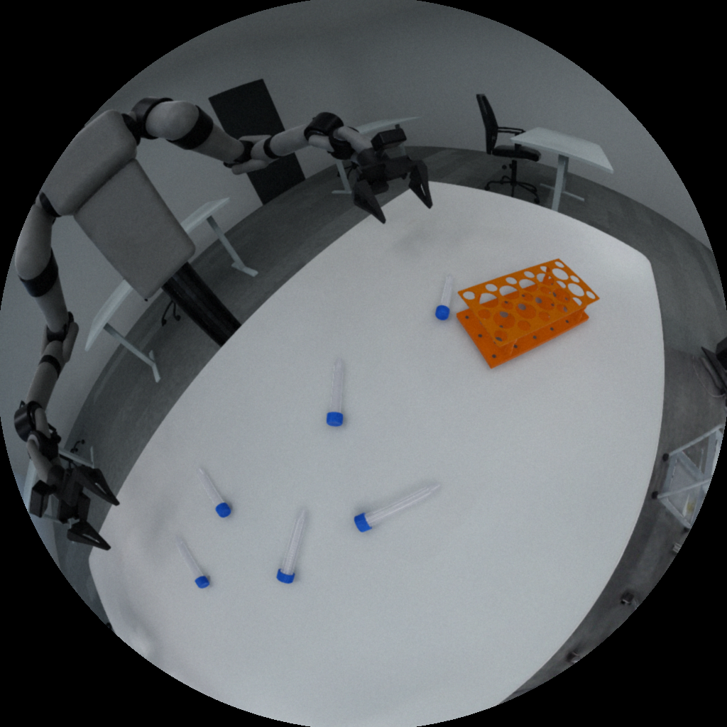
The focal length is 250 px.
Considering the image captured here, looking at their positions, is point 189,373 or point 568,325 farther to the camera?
point 189,373

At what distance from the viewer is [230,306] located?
1914mm

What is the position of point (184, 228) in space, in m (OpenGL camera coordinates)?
(-1.394, 1.056, -1.431)

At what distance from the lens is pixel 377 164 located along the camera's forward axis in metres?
0.328

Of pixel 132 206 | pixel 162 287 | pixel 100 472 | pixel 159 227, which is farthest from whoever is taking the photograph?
pixel 162 287

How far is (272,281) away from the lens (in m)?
1.914

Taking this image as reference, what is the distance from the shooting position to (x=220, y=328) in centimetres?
69.2

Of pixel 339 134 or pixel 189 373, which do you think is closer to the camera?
pixel 339 134

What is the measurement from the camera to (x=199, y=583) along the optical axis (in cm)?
21.3

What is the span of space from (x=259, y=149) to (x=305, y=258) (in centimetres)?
161.4

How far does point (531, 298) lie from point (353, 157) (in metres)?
0.406

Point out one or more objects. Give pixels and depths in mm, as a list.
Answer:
- blue capped tube (417, 495): 244 mm
- orange test tube rack (542, 313): 320 mm

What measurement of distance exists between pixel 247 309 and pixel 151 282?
4.979ft

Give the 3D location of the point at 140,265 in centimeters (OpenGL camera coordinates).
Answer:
(-45.8, 20.0, -34.8)

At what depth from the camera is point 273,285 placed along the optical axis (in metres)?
1.876

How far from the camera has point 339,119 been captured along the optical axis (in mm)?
324

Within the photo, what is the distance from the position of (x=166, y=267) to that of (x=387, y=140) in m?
0.487

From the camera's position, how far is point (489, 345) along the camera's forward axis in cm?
31.9
